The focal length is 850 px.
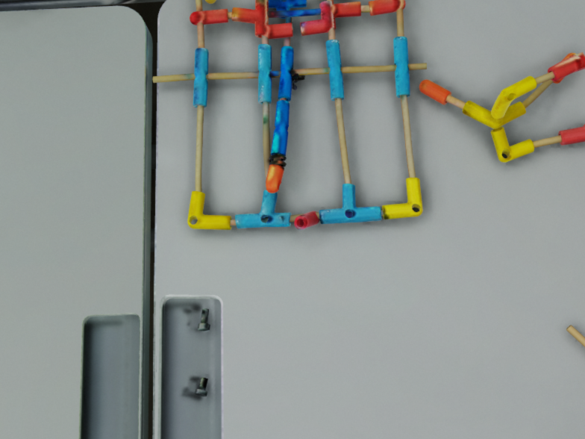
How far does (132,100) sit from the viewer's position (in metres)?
0.612

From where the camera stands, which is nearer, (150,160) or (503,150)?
(503,150)

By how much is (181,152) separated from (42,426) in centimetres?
20.9

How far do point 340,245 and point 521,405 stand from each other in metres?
0.159

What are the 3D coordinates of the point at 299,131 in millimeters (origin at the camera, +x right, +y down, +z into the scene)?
(5, -62, 599)

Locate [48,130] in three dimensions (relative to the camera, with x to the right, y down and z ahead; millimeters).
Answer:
(-175, -64, 611)

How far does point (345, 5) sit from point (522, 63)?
5.17 inches

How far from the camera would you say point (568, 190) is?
0.579 m

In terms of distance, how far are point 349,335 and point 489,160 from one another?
0.155 meters

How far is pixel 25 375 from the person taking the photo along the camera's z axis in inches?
22.62

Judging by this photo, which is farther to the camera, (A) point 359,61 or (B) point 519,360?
(A) point 359,61

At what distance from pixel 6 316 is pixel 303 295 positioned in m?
0.205

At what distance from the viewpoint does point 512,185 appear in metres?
0.582

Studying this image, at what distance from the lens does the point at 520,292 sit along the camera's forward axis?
566 millimetres

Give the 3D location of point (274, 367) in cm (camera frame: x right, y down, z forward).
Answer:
(-1.2, 9.9, 56.6)

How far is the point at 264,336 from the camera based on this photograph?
0.570 meters

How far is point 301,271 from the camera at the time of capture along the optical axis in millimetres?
578

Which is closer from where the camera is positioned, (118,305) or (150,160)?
(118,305)

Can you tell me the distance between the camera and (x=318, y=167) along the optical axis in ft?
1.946

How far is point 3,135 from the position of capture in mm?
612

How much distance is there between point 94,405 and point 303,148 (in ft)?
0.747
